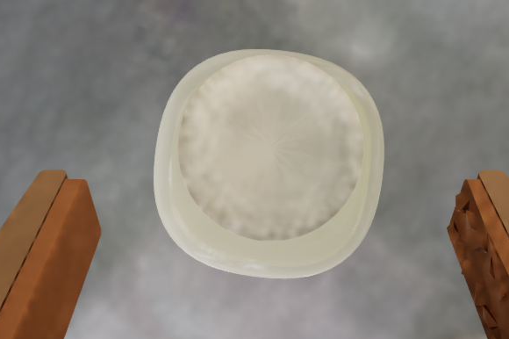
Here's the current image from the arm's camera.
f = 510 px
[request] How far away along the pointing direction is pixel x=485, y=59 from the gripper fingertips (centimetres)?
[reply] ~18.0 cm
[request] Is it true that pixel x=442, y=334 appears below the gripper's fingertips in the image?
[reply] yes
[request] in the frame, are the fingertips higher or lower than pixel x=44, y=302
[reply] higher
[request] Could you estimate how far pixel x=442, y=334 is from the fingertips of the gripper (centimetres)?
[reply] ~21.1 cm
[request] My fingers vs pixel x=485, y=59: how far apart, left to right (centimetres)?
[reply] right by 11.0 cm
